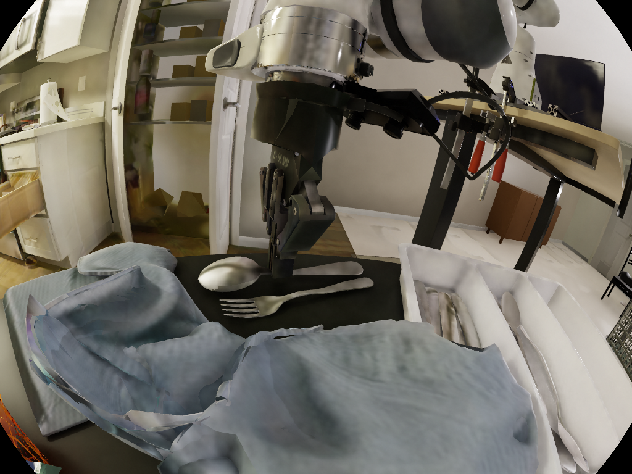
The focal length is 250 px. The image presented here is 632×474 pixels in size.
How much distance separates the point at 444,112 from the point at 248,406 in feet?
2.688

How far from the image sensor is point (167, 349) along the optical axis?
0.109 m

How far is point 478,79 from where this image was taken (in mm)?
398

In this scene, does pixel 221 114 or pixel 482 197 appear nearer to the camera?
pixel 482 197

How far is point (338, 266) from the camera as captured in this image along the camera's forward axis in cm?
27.4

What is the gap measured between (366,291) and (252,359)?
0.185 m

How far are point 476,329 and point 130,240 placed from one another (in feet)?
5.617

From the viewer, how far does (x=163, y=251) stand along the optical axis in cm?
23.3

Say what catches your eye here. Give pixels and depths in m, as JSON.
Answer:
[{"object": "knife", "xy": [466, 317], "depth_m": 0.220}, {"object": "spoon", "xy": [229, 275], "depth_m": 0.218}, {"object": "forks", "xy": [263, 307], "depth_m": 0.215}]

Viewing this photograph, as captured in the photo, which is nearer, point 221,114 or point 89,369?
point 89,369

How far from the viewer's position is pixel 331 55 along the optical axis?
134 mm

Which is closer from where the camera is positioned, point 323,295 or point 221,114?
point 323,295

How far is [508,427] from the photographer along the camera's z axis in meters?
0.069

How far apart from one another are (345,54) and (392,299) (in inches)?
9.17

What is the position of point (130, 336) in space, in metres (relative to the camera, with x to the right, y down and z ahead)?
(-0.101, 0.054, 0.104)

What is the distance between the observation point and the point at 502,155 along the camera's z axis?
1.385ft

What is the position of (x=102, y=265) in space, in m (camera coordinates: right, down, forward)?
(-0.169, 0.022, 0.148)

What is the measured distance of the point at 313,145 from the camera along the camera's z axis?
0.549 feet
